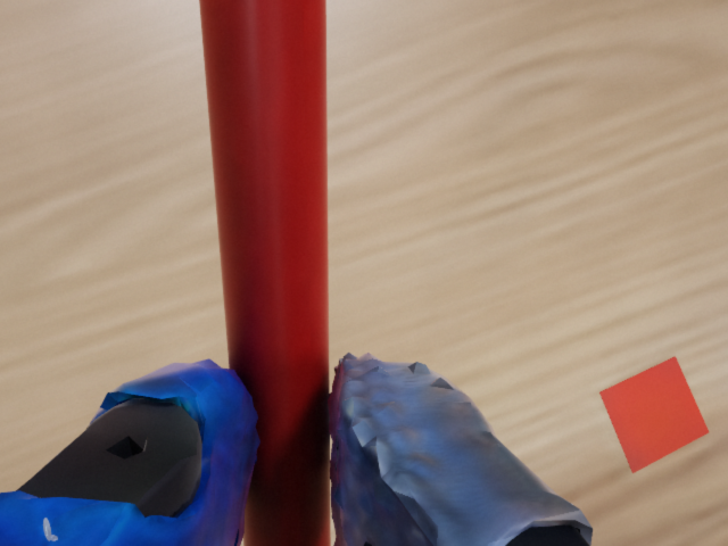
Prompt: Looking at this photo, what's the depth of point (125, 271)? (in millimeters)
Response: around 204 mm

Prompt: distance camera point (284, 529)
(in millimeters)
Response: around 87 mm

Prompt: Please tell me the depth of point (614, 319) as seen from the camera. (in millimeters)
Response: around 229 mm

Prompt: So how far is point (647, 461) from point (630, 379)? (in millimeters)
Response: around 19 mm

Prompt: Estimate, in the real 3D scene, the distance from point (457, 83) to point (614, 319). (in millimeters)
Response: around 63 mm

